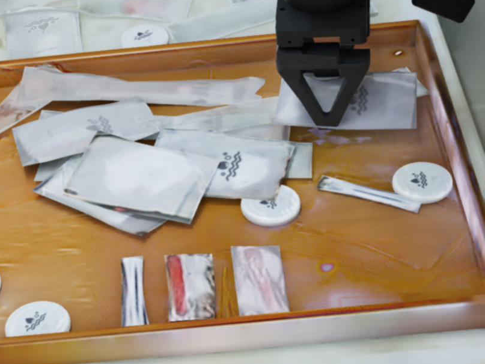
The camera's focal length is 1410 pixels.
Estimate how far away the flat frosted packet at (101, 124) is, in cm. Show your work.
True size ≈ 11.2 cm
Edge pixels: (16, 145), (152, 113)
Apparent size = √((152 - 16)² + (145 - 113)²) = 140 px
Depth = focal length · true size / apparent size = 1410 · 11.2 / 140 = 112.8 cm
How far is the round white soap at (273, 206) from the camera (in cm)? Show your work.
True size ≈ 4.2 cm
Edge pixels: (245, 217), (299, 198)
Apparent size = √((299 - 245)² + (217 - 198)²) = 57 px
Depth = focal length · true size / apparent size = 1410 · 4.2 / 57 = 103.9 cm
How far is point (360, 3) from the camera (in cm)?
102.4
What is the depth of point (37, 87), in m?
1.167
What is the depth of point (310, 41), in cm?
110.2
